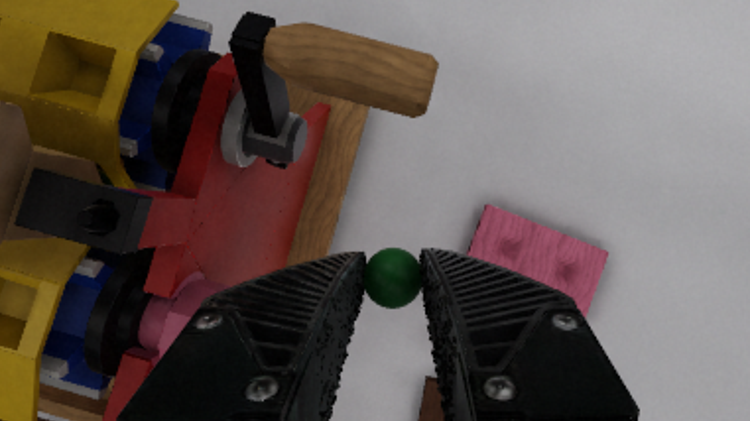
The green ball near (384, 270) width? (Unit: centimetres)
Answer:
1.6 centimetres
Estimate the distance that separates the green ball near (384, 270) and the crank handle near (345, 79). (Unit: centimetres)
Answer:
5.5 centimetres
